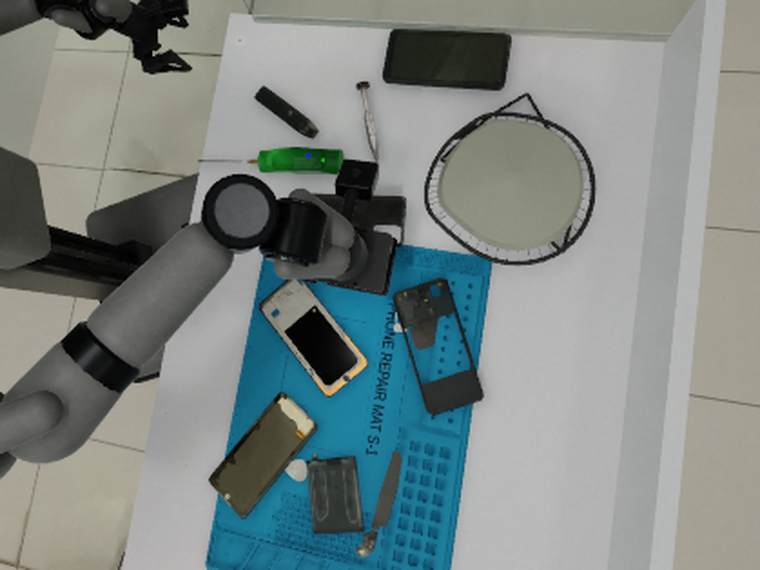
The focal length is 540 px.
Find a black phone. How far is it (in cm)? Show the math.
Location: (416, 62)
Edges: (386, 55), (507, 62)
Size in the image = √((507 − 386)² + (62 − 55)²) = 121 px
Real size ≈ 16.0 cm
Depth = focal length × real size / size in the image = 540 × 16.0 / 121 = 71.4 cm
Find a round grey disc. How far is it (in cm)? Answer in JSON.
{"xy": [519, 184], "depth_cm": 57.9}
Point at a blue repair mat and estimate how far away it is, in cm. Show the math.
Location: (389, 405)
Edges: (236, 400), (469, 432)
Size in the image = √((469 − 236)² + (432 − 400)²) = 235 px
Real size ≈ 30.1 cm
Depth = focal length × real size / size in the image = 540 × 30.1 / 235 = 69.2 cm
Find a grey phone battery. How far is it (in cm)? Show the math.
Location: (325, 476)
Edges: (331, 457), (338, 533)
Size in the image = √((338 − 331)² + (533 − 457)²) = 76 px
Real size ≈ 8.9 cm
Depth = focal length × real size / size in the image = 540 × 8.9 / 76 = 63.2 cm
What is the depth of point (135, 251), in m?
1.32
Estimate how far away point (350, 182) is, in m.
0.59
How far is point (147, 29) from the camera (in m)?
0.94
